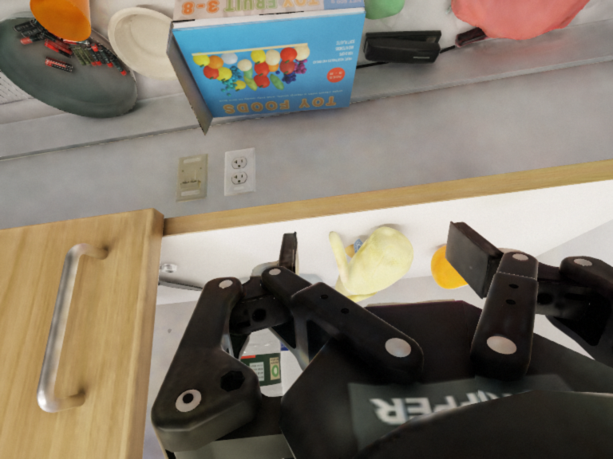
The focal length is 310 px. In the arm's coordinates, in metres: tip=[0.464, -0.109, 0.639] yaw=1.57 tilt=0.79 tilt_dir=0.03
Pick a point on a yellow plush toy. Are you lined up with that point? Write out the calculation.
Yellow plush toy: at (389, 255)
Going straight down, the gripper lands: above the image
Error right in the image ≈ 0.034 m
Error up in the image ≈ -0.094 m
Image right, in the arm's axes = (cos(yaw), sin(yaw)) = (cos(1.57), sin(1.57)) = (0.001, 1.000)
Image up, in the arm's axes = (-sin(yaw), cos(yaw)) = (-1.000, 0.001)
Move = error right × image right + error up × image up = 0.034 × (0.001, 1.000) + (-0.094) × (-1.000, 0.001) = (0.094, 0.034) m
New position = tip + move = (0.464, -0.109) + (0.094, 0.034) = (0.558, -0.075) m
Length of the move = √(0.094² + 0.034²) = 0.100 m
Lined up (within 0.02 m)? 0.100 ≥ 0.02, so no
